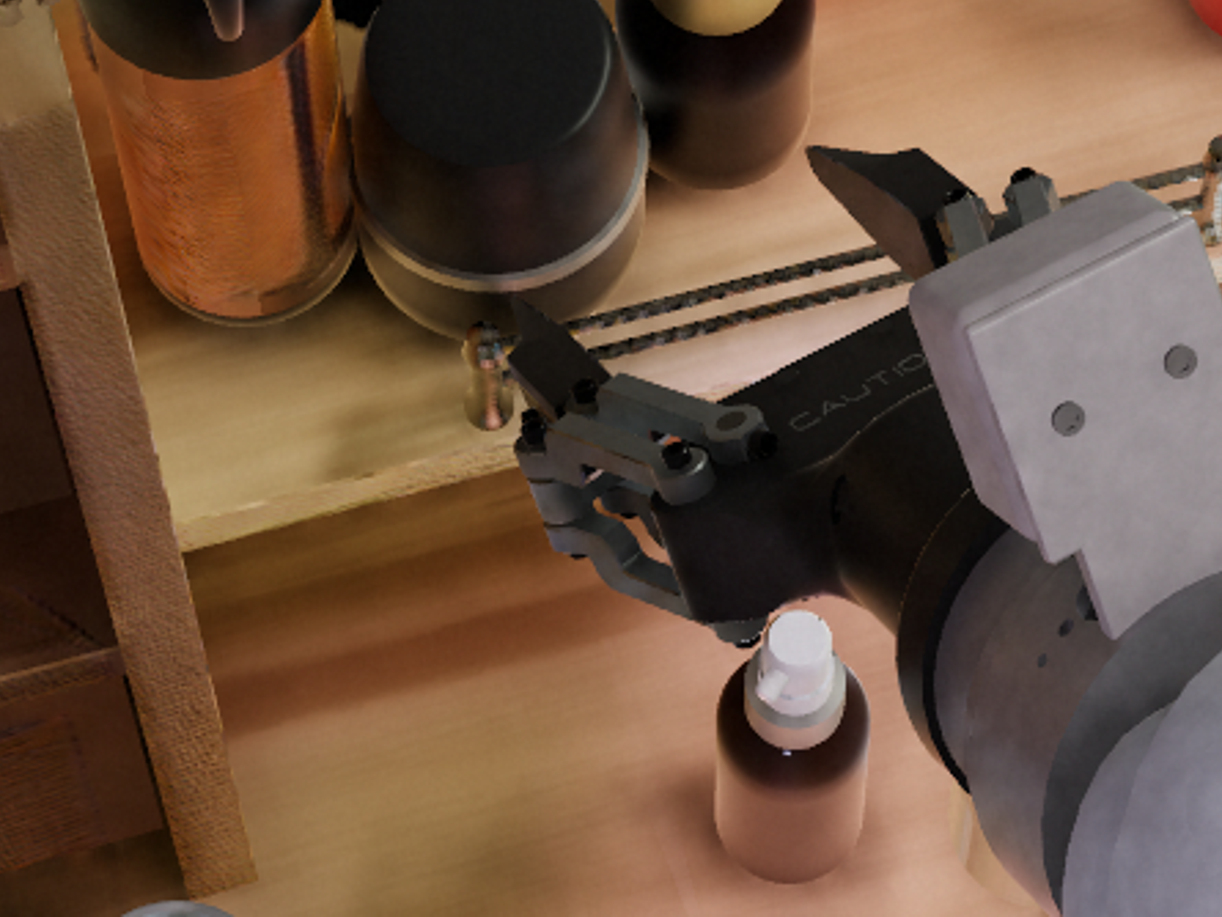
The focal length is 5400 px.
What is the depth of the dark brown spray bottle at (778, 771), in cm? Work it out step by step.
Real size ≈ 3.3 cm
Opposite edges: (717, 771), (867, 771)
Size in the image = 867 − 717 = 150 px
Distance from the camera = focal length × real size ÷ size in the image = 5400 × 3.3 ÷ 150 = 118.8 cm
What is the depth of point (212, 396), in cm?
116.7
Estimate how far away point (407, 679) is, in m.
1.245
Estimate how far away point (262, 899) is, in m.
1.221
